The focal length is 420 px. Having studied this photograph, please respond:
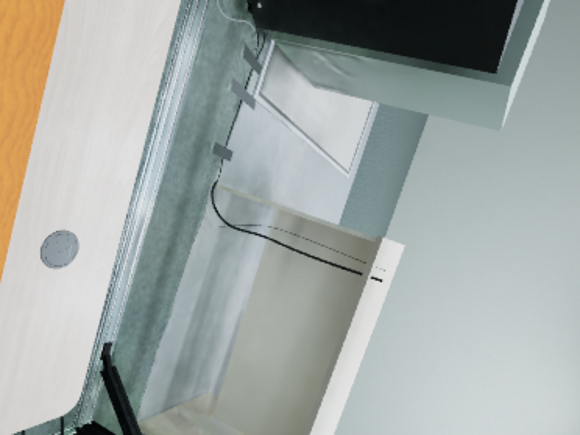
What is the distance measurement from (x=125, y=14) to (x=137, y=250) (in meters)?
1.125

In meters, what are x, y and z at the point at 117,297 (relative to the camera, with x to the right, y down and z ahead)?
(-0.597, 0.302, 1.511)

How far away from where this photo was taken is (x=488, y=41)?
1351 mm

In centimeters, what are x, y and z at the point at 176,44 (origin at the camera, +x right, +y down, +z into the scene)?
(-34.5, -52.6, 148.9)

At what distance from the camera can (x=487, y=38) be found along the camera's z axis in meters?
1.348

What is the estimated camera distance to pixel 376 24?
4.960 ft

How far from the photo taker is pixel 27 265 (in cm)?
49.2

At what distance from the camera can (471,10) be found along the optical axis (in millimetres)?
1326

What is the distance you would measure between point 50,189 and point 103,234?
0.317 ft

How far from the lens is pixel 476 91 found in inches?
65.05

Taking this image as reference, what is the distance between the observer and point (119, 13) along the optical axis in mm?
523

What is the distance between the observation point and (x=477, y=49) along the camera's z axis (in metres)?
1.382

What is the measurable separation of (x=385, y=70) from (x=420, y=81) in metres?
0.145

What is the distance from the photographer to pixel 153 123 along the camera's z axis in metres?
1.490

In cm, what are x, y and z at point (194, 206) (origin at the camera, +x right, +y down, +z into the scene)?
(-37.6, -1.8, 178.9)
